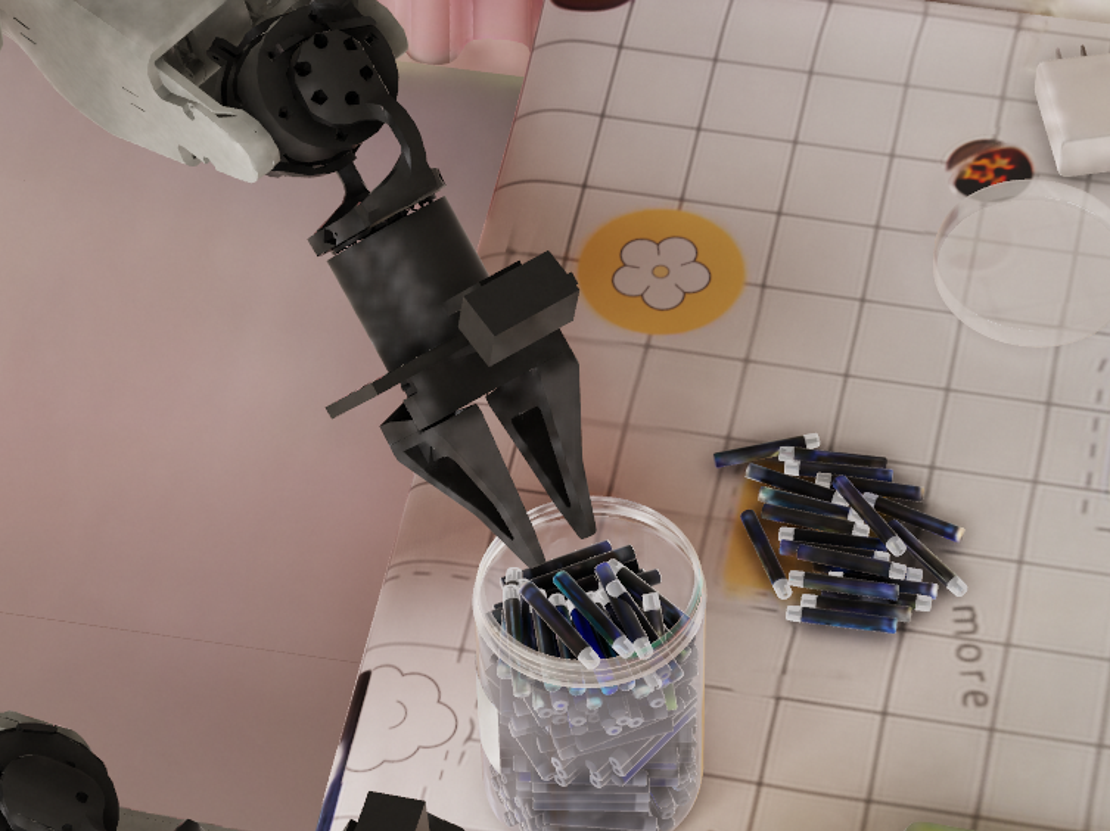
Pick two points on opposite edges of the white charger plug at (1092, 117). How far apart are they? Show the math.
Actual size ~ 6.2 cm
Edge pixels: (1075, 57), (1108, 170)
Size in the image = sqrt((1108 - 1075)**2 + (170 - 57)**2) = 118 px
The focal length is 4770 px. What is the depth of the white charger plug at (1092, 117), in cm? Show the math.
Depth = focal length * actual size / size in the image = 4770 * 6.2 / 118 = 250.6 cm
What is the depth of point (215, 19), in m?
2.029
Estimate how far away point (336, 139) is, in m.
1.972
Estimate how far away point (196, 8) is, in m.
1.993
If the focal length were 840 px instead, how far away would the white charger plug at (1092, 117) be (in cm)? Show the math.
Depth = focal length * actual size / size in the image = 840 * 6.2 / 118 = 44.1 cm
